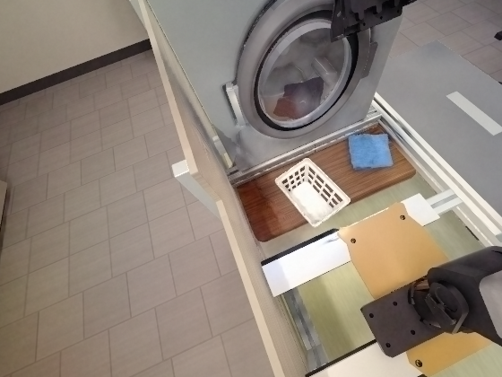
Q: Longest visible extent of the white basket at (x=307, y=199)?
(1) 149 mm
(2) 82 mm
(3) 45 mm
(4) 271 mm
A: (1) 149 mm
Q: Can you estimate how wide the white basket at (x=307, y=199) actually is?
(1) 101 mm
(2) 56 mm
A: (1) 101 mm
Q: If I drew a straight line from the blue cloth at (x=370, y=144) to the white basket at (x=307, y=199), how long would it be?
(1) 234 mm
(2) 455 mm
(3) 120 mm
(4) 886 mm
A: (1) 234 mm
